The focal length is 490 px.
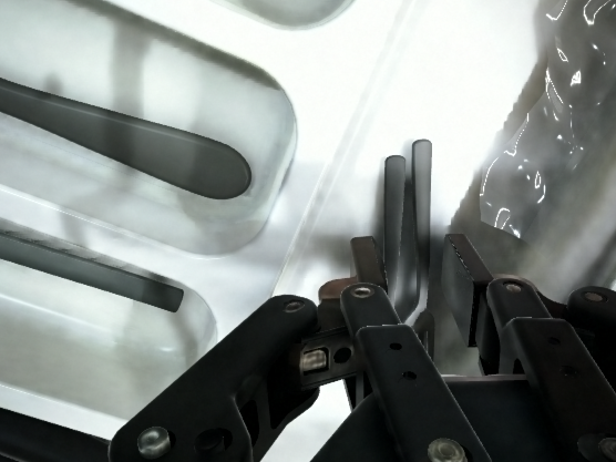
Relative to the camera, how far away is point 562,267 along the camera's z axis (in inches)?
6.00

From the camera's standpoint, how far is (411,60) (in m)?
0.154

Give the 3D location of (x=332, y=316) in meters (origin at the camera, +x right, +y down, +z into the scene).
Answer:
(0.006, 0.022, 0.127)

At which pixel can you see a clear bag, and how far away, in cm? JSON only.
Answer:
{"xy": [581, 98], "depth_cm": 15.4}

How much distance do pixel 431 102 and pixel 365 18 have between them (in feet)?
0.161

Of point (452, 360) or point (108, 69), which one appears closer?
point (108, 69)

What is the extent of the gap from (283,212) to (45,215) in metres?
0.066

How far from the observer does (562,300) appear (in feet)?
0.485

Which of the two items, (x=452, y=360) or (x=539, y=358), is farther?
(x=452, y=360)

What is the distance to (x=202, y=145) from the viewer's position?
0.160m

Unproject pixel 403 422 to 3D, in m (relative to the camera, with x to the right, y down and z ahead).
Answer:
(0.015, 0.030, 0.079)

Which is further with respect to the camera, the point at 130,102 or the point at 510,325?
the point at 130,102

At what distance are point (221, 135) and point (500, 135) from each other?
0.093 meters

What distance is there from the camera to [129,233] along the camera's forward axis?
0.460ft

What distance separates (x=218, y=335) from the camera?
152 millimetres

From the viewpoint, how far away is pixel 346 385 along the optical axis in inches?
5.01

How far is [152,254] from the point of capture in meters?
0.142
